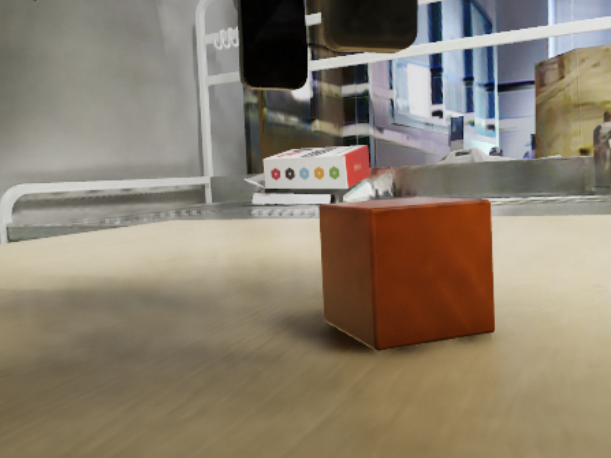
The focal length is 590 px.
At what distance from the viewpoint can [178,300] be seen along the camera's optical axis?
24.8 centimetres

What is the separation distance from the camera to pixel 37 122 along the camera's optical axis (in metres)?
1.02

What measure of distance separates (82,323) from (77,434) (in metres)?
0.10

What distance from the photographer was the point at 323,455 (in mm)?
105

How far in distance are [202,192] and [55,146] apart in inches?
17.54

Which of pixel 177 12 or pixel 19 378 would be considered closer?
pixel 19 378

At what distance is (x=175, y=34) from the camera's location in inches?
53.39

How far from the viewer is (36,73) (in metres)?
1.02

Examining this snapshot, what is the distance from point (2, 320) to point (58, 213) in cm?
89.8

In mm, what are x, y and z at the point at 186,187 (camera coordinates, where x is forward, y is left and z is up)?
(1393, 280, 97)

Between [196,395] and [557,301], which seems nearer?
[196,395]

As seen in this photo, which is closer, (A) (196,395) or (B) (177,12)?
(A) (196,395)

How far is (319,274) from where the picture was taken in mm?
294

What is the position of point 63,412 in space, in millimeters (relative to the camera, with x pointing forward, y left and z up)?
(131, 54, -41)

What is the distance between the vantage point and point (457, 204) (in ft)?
0.55

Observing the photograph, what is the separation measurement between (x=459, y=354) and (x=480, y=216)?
40 millimetres

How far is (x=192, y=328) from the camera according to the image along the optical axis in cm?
19.9

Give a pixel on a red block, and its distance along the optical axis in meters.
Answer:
(408, 282), 0.163 meters
